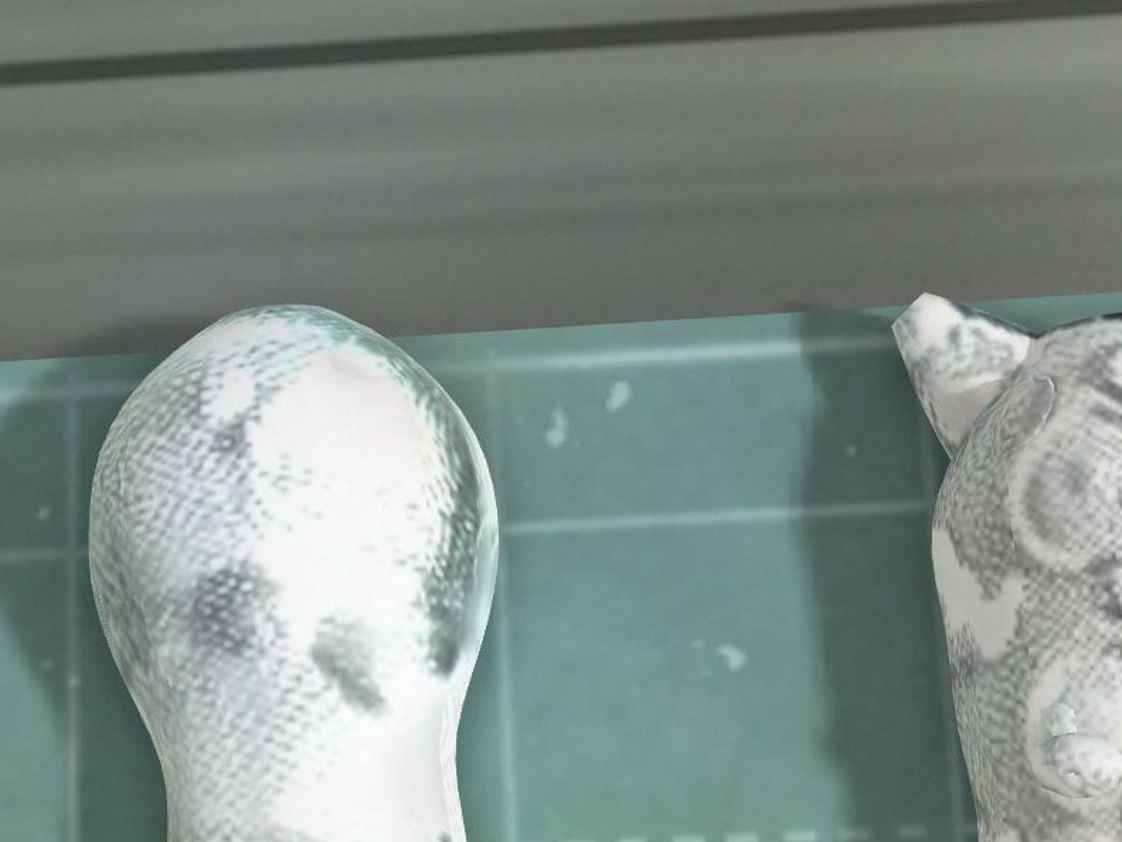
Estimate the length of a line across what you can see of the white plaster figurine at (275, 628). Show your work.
Real size ≈ 4.2 cm
Opposite edges: (102, 628), (485, 628)
Size in the image = 485 - 102 = 383 px
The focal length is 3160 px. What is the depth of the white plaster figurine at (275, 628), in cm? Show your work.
Depth = focal length * real size / size in the image = 3160 * 4.2 / 383 = 34.7 cm
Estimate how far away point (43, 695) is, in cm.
36.3
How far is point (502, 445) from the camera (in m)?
0.367
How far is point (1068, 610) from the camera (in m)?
0.327
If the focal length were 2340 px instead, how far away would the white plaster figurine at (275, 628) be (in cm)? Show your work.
Depth = focal length * real size / size in the image = 2340 * 4.2 / 383 = 25.7 cm
